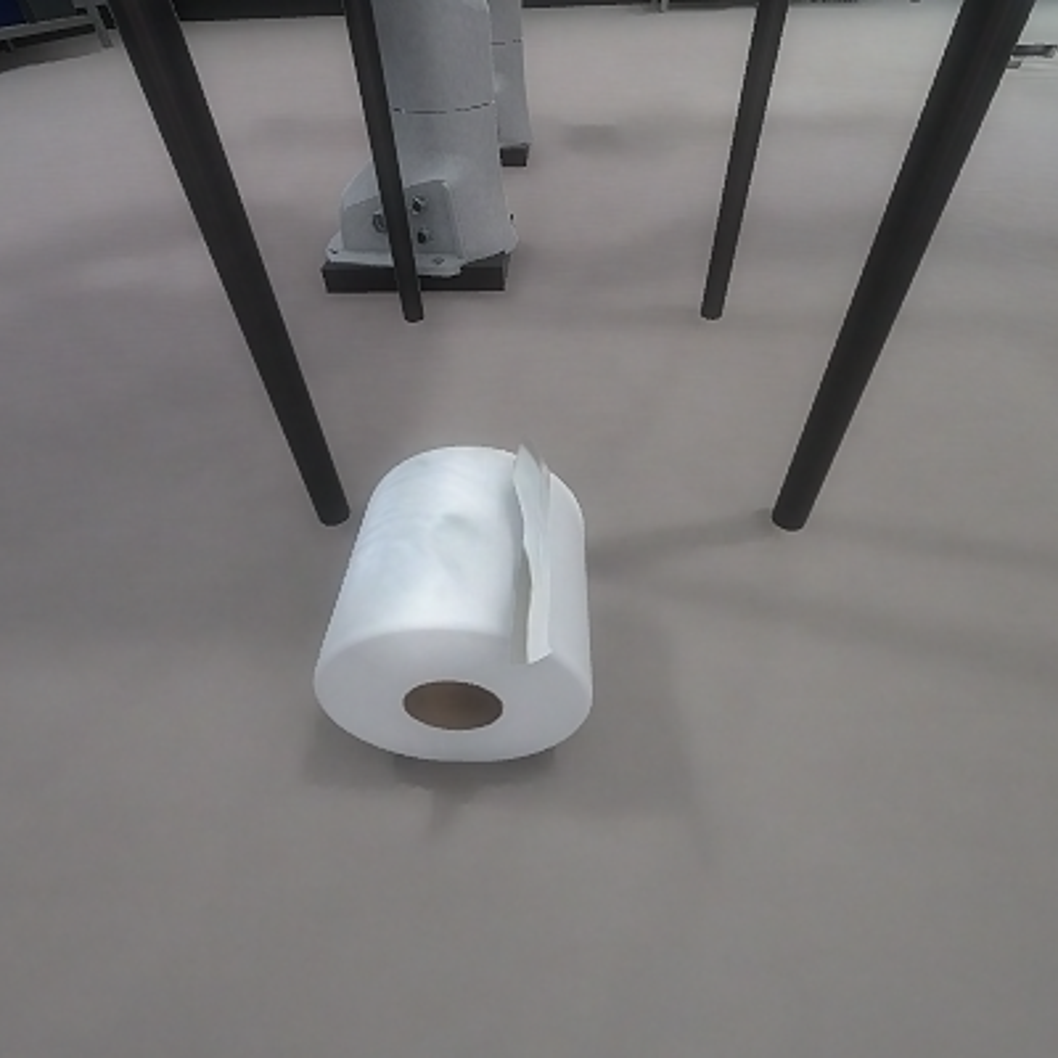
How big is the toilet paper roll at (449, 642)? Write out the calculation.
Real size ≈ 14.7 cm
Opposite edges: (439, 449), (456, 761)
Size in the image = √((456 - 439)² + (761 - 449)²) = 312 px
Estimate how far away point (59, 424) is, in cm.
49.5
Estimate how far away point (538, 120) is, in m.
1.26
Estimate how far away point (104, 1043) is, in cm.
21.2
